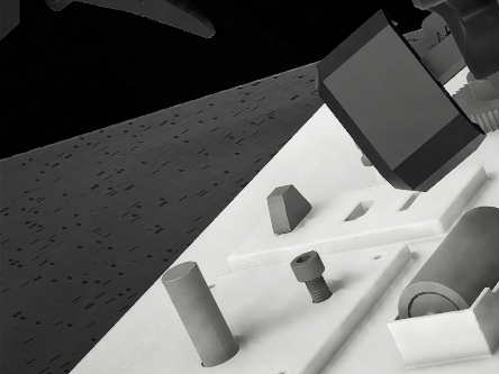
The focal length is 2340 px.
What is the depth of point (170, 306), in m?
1.064
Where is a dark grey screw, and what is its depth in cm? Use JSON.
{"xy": [316, 284], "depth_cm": 96.9}
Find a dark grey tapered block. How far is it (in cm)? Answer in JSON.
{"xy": [281, 207], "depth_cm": 105.8}
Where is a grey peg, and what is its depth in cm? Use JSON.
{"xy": [214, 333], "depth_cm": 95.3}
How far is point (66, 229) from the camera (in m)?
1.247
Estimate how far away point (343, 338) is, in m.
0.942
